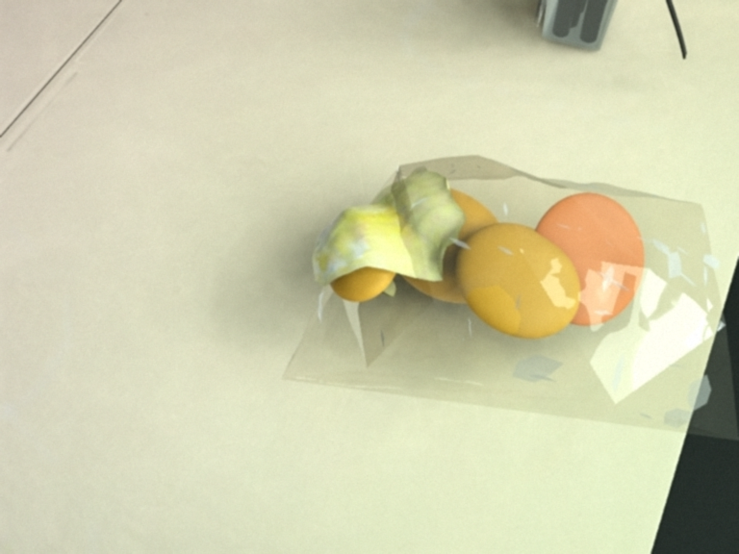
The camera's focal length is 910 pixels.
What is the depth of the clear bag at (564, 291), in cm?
41.1
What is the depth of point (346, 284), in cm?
41.6
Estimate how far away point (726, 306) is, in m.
1.390
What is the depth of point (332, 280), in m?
0.414
